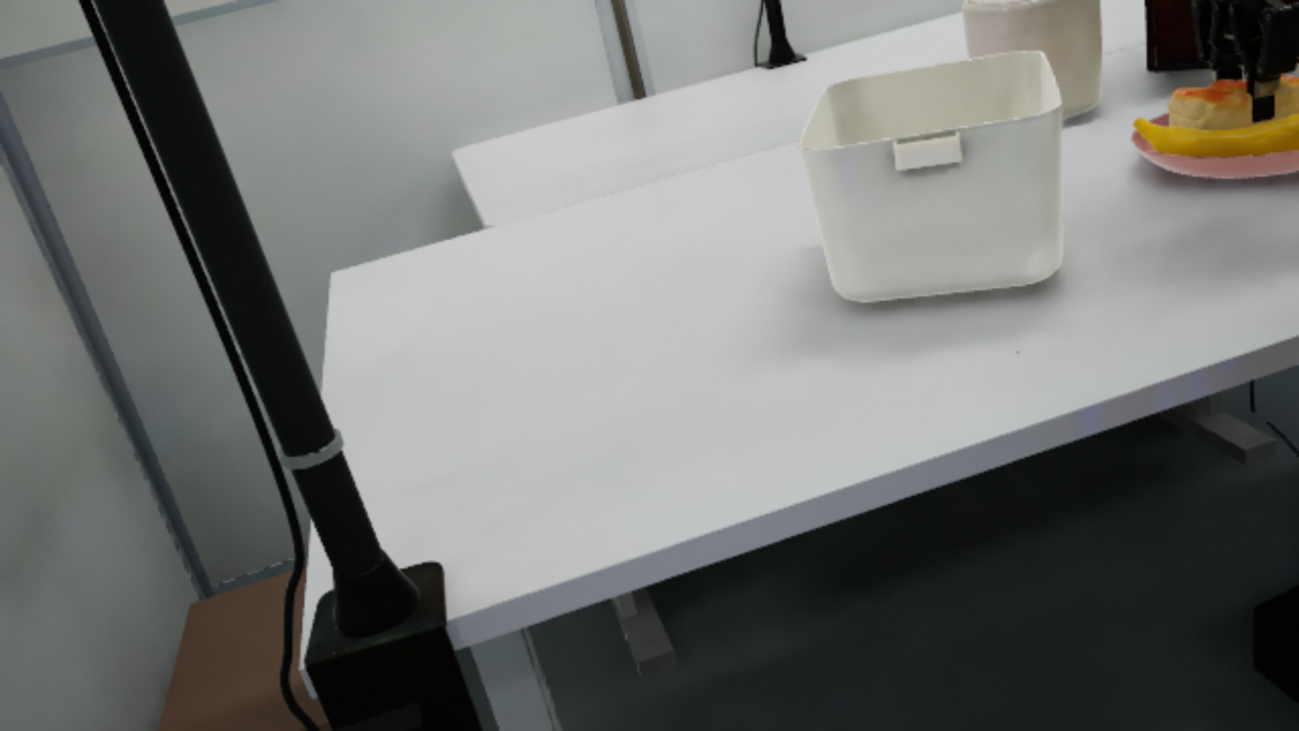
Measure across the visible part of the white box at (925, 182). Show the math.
Real size ≈ 17.8 cm
Edges: (811, 201), (1061, 161)
Apparent size = √((1061 - 811)² + (201 - 161)²) = 253 px
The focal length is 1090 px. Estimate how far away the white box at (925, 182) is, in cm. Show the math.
Depth = focal length × real size / apparent size = 1090 × 17.8 / 253 = 76.7 cm
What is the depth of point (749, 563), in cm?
189.6
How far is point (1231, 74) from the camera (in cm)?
99.7
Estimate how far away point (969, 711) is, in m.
1.475
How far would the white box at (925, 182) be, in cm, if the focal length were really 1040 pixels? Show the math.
Depth = focal length × real size / apparent size = 1040 × 17.8 / 253 = 73.2 cm
